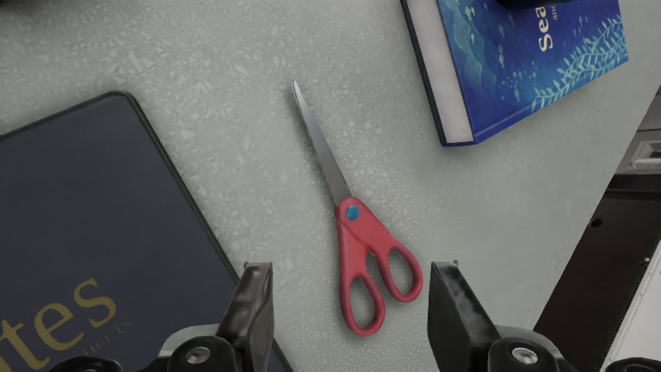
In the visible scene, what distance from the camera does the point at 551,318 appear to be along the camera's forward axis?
125.6 centimetres

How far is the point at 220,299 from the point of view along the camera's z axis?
0.253m

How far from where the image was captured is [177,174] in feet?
0.794

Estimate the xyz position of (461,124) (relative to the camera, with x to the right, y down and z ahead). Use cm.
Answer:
(9.6, -4.5, 33.0)

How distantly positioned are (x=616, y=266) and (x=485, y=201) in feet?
3.629

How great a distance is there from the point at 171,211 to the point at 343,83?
13.9 cm

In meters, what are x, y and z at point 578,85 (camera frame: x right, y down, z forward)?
(0.215, -0.087, 0.392)

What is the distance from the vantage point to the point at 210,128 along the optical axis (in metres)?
0.255

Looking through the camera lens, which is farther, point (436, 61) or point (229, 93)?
point (436, 61)

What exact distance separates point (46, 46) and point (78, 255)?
9.9 cm

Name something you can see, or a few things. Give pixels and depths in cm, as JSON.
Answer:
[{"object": "red scissors", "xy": [355, 226], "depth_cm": 29.8}]

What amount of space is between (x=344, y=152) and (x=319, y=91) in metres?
0.044

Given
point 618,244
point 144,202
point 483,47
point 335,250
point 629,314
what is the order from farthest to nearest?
point 618,244 > point 629,314 > point 483,47 > point 335,250 > point 144,202

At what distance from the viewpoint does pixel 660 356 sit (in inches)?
47.03

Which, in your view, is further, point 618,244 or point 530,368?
point 618,244

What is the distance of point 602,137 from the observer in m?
0.479

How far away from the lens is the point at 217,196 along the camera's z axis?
0.258 metres

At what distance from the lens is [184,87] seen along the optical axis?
0.247m
